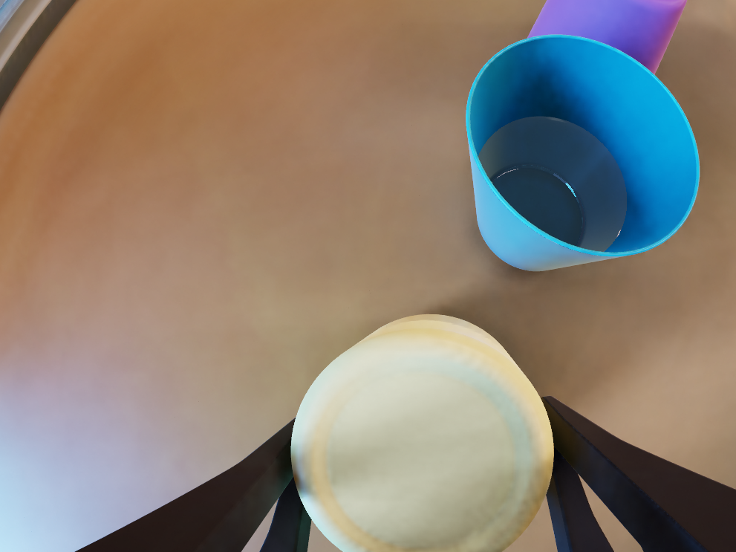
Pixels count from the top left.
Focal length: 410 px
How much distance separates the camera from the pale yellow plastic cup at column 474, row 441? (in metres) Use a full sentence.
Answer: Relative to the camera, the pale yellow plastic cup at column 474, row 441 sits at a depth of 0.073 m.
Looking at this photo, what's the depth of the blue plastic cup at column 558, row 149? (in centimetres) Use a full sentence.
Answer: The distance between the lens and the blue plastic cup at column 558, row 149 is 14.7 cm.
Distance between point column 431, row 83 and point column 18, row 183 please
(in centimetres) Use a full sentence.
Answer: The segment joining point column 431, row 83 and point column 18, row 183 has a length of 33.9 cm.
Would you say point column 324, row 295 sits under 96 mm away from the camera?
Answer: no
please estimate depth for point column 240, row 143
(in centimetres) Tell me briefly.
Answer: Point column 240, row 143 sits 21.7 cm from the camera.
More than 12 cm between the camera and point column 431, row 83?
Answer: yes
